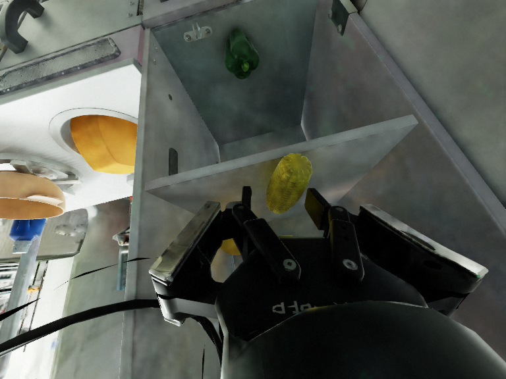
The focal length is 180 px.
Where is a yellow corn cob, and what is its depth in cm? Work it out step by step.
Pixel: (282, 199)
Endpoints: (271, 175), (303, 191)
Size in the image = √((303 − 271)² + (191 − 175)²) = 36 px
Real size ≈ 2.9 cm
Depth = focal length × real size / size in the image = 180 × 2.9 / 36 = 14.5 cm
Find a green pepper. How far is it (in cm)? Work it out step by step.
Pixel: (240, 64)
Endpoints: (225, 41), (254, 69)
Size in the image = √((254 − 225)² + (69 − 41)²) = 40 px
Real size ≈ 6.0 cm
Depth = focal length × real size / size in the image = 180 × 6.0 / 40 = 27.0 cm
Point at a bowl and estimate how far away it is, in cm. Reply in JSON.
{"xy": [31, 199], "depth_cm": 27.8}
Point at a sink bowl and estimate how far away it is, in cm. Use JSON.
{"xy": [62, 125], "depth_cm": 25.8}
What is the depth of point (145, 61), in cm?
22.2
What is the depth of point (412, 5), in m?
0.145
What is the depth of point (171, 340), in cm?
15.0
